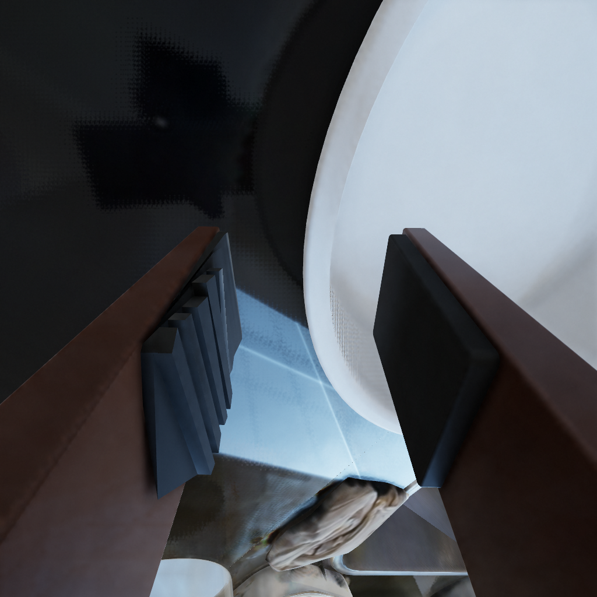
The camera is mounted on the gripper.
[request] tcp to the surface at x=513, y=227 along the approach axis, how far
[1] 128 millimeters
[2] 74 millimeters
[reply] [2] 74 millimeters
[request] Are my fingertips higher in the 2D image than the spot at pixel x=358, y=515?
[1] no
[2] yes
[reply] [2] yes
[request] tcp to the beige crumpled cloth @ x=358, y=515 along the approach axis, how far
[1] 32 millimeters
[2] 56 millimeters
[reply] [2] 56 millimeters
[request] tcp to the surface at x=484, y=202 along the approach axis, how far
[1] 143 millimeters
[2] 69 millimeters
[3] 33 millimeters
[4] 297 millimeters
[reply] [2] 69 millimeters
